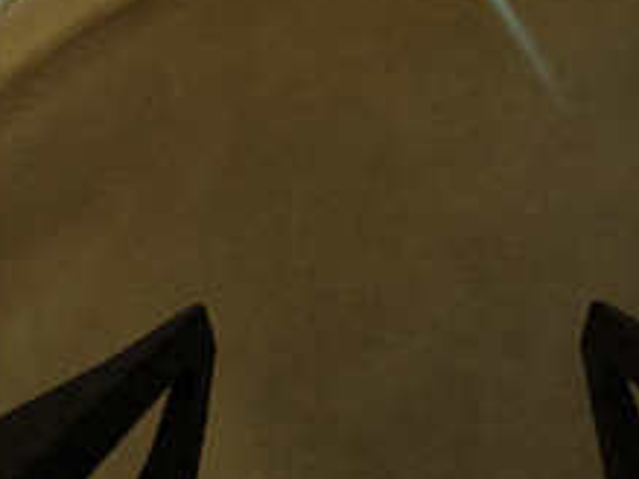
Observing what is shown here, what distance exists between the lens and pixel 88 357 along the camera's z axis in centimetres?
38.8

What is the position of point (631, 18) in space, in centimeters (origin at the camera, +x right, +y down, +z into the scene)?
(21.4, -16.1, 30.8)

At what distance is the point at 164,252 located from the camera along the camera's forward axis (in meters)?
0.385

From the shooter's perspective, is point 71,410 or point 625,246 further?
point 625,246

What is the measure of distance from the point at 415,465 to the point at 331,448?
53 mm

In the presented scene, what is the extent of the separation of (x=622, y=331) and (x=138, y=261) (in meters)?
0.360

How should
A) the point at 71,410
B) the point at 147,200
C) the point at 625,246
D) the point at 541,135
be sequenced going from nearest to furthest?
1. the point at 71,410
2. the point at 625,246
3. the point at 541,135
4. the point at 147,200

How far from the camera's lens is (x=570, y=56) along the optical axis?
31.7 cm

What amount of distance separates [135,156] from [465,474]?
343 mm

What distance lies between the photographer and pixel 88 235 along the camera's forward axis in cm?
41.9

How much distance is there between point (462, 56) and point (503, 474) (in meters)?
0.272

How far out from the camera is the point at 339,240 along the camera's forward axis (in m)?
0.339

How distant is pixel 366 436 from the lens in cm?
30.0

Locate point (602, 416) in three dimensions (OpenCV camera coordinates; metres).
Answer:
(0.061, 0.039, 0.100)

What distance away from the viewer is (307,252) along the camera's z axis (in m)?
0.344

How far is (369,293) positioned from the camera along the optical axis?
323 mm

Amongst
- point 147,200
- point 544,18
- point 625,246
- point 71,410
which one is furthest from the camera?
point 147,200

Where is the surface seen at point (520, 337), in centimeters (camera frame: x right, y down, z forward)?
(11.4, 5.6, 28.4)

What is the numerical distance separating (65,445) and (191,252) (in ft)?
1.038

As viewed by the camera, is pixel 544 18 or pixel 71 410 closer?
pixel 71 410

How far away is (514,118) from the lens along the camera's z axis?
319mm

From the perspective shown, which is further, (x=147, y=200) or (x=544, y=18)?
(x=147, y=200)

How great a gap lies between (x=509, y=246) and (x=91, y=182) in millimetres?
342
